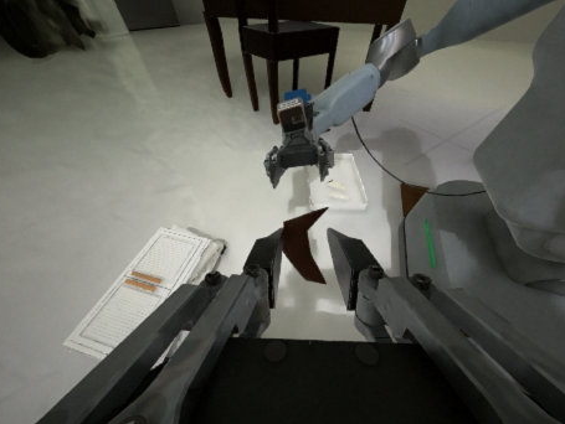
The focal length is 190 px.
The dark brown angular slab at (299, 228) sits 0.125 m from the camera.
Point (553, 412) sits 0.026 m from the camera.
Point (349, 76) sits 0.479 m from the camera.
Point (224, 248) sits 0.727 m from the camera.
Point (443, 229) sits 0.481 m from the camera.
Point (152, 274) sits 0.579 m from the camera.
